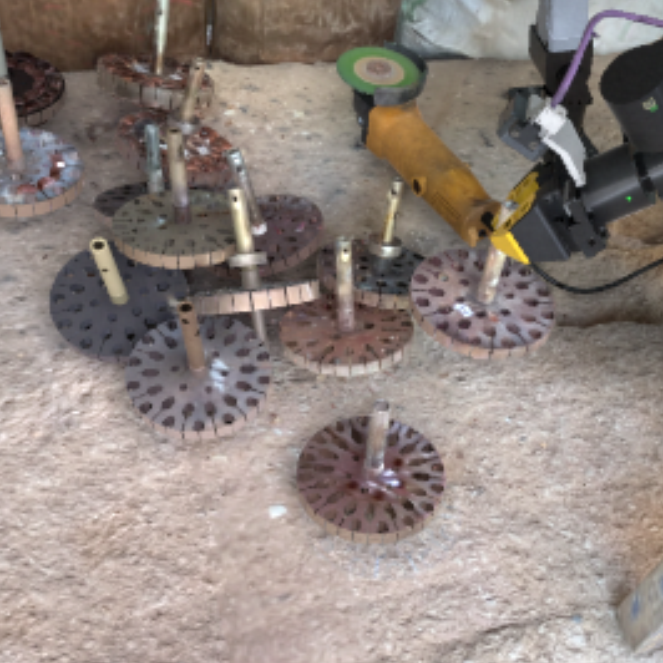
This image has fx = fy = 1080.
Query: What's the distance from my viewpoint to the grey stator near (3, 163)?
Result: 128.2 cm.
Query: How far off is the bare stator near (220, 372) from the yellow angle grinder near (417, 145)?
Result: 41.7 cm.
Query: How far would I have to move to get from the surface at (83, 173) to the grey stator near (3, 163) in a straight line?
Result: 8.4 cm.
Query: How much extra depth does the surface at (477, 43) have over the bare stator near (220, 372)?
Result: 50.3 cm.
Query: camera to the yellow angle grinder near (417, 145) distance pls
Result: 132.3 cm.
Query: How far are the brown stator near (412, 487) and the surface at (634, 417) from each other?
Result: 28.0 cm.
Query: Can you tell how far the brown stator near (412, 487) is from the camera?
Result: 99.5 cm.
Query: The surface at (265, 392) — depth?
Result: 106.5 cm.
